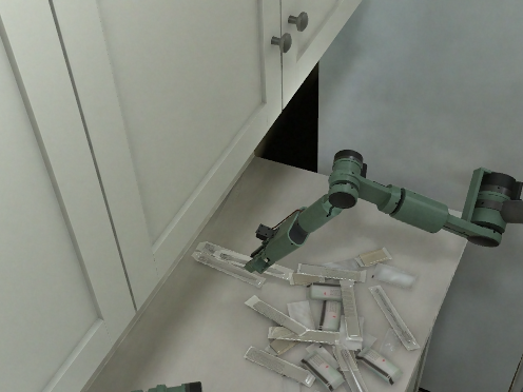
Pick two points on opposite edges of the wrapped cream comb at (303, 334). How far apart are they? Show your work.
Physical size ≈ 15.1 cm
Edges: (268, 331), (339, 338)
Apparent size = sqrt((339 - 268)^2 + (338 - 331)^2) = 71 px
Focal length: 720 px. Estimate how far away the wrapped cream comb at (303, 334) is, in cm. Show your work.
Depth = focal length * physical size / apparent size = 720 * 15.1 / 71 = 153.1 cm
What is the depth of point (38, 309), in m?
0.736
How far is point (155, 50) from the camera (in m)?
0.782
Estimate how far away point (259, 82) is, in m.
1.069
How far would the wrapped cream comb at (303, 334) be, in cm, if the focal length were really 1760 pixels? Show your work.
Depth = focal length * physical size / apparent size = 1760 * 15.1 / 71 = 374.3 cm
